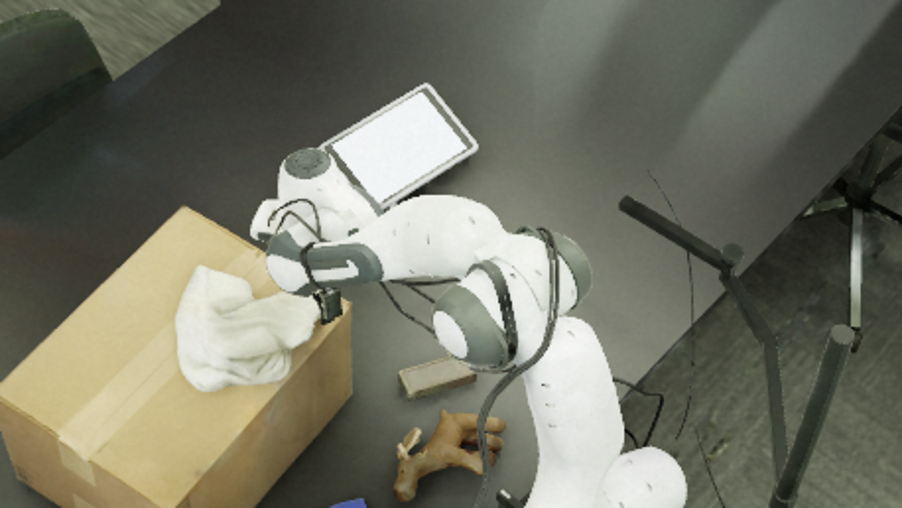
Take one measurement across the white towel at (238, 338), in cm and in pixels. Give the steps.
Actual size ≈ 19.5 cm
Opposite edges: (175, 321), (291, 353)
Size in pixels = √((291 − 175)² + (353 − 321)²) = 120 px
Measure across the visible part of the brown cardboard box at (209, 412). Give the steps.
Actual size ≈ 43.1 cm
Opposite edges: (82, 303), (281, 474)
Size in pixels = √((281 − 82)² + (474 − 303)²) = 262 px
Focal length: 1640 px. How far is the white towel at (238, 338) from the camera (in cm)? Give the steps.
Depth = focal length × actual size / size in pixels = 1640 × 19.5 / 120 = 266.5 cm
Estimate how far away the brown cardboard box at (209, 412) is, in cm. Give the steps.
Depth = focal length × actual size / size in pixels = 1640 × 43.1 / 262 = 269.8 cm
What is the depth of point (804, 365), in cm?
386.3
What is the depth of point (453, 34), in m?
3.417
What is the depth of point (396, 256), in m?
2.158
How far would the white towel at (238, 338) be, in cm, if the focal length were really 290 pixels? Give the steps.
Depth = focal length × actual size / size in pixels = 290 × 19.5 / 120 = 47.1 cm
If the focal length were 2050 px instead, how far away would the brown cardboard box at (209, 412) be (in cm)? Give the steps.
Depth = focal length × actual size / size in pixels = 2050 × 43.1 / 262 = 337.2 cm
